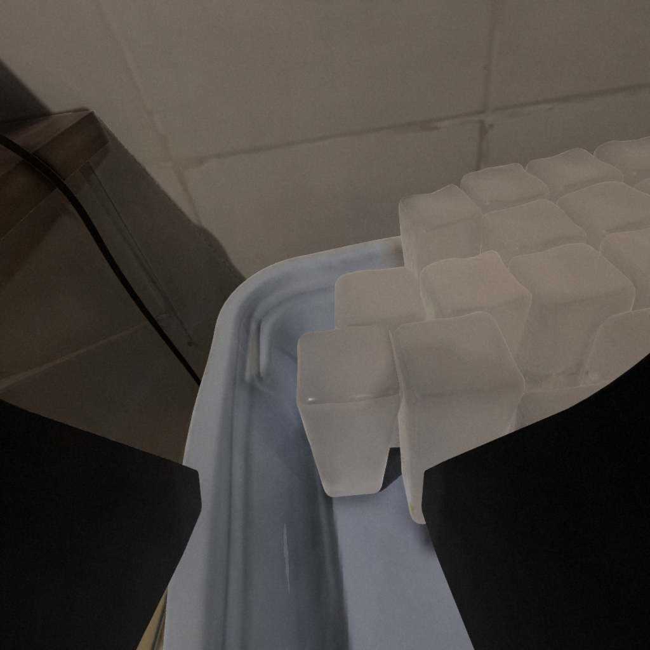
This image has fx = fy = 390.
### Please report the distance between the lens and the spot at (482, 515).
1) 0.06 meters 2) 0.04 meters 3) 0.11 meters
1)

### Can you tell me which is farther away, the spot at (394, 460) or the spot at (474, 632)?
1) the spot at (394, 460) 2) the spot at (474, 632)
1)

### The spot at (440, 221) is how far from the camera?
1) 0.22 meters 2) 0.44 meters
1)

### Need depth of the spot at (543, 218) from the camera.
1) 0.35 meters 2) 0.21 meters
2)

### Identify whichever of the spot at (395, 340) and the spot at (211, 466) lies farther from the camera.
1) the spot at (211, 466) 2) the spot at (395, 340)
1)

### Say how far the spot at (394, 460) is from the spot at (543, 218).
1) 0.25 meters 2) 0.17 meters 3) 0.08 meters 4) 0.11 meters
2)

